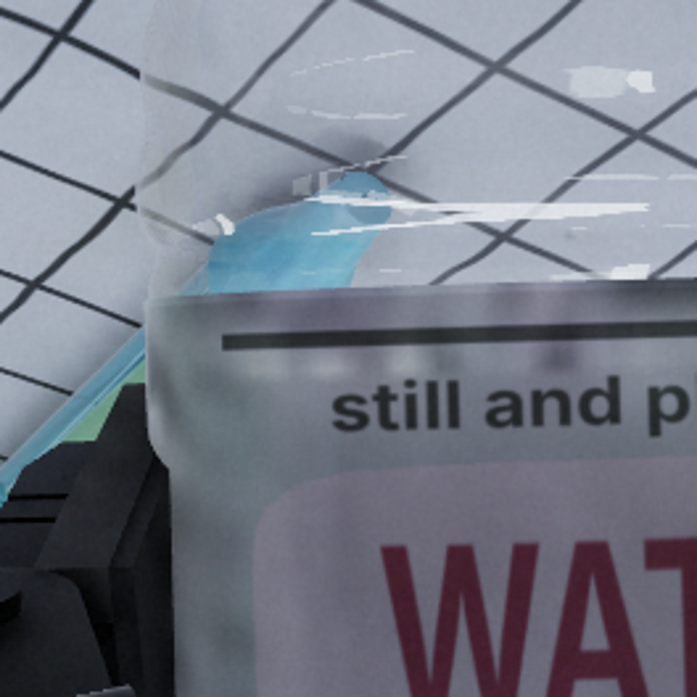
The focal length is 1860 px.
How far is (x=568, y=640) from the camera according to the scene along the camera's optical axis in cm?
12.4

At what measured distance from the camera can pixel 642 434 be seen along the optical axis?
0.408ft

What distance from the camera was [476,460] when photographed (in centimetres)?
12.5

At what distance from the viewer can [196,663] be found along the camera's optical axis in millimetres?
133

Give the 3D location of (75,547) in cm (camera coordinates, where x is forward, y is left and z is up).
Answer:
(12.4, 1.8, -1.3)

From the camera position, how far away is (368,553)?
126mm

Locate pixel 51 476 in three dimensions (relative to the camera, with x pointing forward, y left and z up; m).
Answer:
(0.146, 0.023, -0.010)

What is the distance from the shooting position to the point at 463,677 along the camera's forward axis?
0.125 meters

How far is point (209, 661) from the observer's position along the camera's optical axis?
13.2cm

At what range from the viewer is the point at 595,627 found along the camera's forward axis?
0.124m

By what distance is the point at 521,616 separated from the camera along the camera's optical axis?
0.124 m

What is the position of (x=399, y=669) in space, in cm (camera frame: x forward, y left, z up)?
(12.5, -0.3, -2.2)
